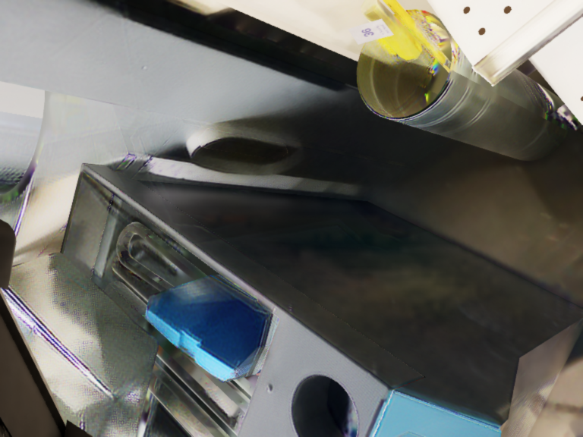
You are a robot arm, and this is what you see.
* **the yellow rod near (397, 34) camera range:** 32.7 inches.
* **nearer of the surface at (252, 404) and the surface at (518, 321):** The surface at (252, 404).
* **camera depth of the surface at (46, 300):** 31.5 inches.
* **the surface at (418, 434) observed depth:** 22.7 inches.
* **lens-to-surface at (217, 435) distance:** 31.6 inches.
